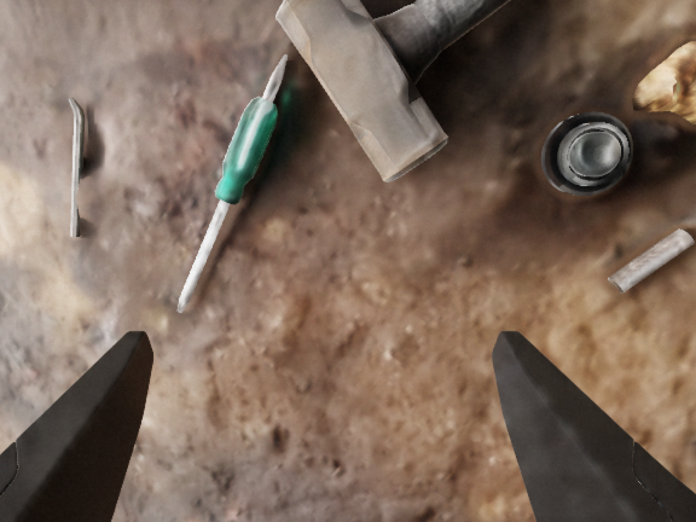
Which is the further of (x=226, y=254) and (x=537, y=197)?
(x=226, y=254)

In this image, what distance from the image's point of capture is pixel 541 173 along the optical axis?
0.257m

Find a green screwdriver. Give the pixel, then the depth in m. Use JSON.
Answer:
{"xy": [239, 174], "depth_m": 0.258}

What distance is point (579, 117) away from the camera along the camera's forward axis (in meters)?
0.243

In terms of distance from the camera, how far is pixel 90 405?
0.088 meters

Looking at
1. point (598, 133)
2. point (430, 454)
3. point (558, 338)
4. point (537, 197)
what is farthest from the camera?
point (430, 454)

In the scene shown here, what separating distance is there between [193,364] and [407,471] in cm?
15.6

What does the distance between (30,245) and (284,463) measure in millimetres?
223

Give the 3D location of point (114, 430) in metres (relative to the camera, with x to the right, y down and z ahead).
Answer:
(-0.049, 0.036, 0.095)

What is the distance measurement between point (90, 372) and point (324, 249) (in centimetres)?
19.1

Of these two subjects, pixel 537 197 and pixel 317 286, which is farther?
pixel 317 286

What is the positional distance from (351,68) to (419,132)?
1.76 inches

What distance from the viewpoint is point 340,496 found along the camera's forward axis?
0.314 metres

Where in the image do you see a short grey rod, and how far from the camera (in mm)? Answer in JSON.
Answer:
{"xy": [668, 250], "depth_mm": 255}

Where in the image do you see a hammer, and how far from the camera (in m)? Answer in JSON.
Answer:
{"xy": [389, 57], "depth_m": 0.219}

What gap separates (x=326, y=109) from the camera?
10.26 inches

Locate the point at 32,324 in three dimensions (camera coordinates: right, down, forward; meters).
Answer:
(-0.220, 0.044, 0.309)

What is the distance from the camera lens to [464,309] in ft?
0.923

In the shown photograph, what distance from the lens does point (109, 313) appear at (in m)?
0.301

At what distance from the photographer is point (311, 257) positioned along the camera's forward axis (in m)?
0.282
